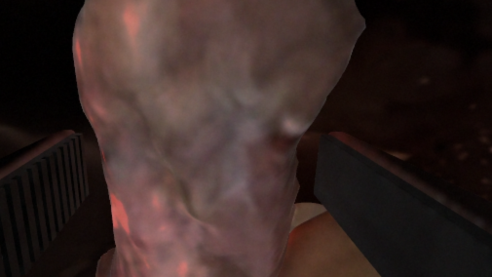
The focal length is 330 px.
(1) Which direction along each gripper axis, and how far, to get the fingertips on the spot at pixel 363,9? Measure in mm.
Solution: The gripper should go 54 millimeters right, 48 millimeters up and 7 millimeters forward.
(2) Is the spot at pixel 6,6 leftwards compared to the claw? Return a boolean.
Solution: True
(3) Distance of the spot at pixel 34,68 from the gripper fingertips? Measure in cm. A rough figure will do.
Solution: About 8 centimeters from the spot at pixel 34,68.
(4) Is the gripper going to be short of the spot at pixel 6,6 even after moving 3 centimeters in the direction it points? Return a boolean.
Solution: False
